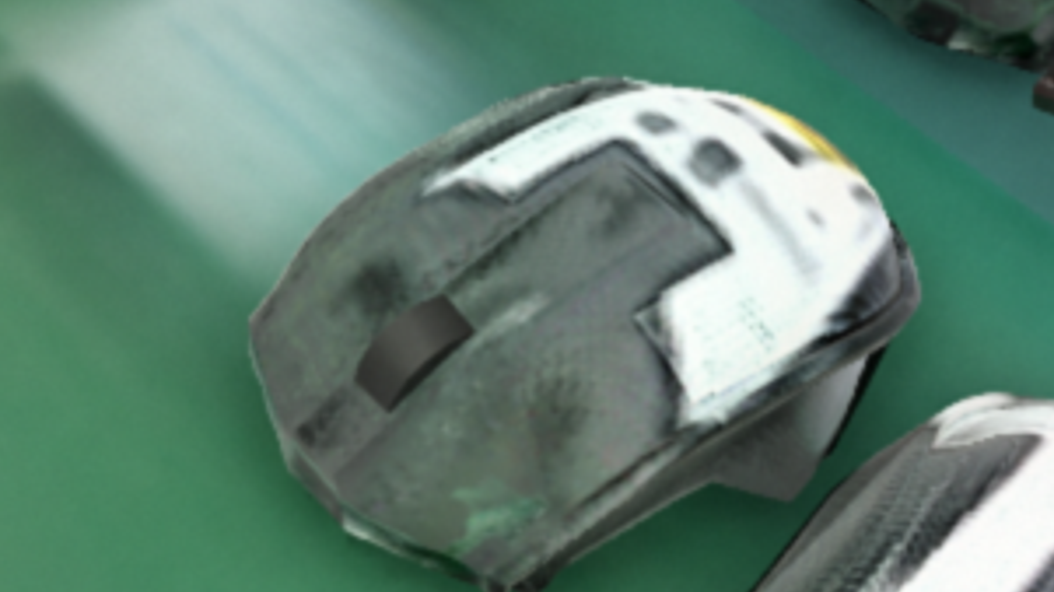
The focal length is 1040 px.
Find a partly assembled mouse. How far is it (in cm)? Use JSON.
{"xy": [597, 383], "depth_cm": 12.8}
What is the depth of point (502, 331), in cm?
12.7
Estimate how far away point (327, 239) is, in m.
0.142
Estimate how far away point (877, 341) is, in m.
0.144
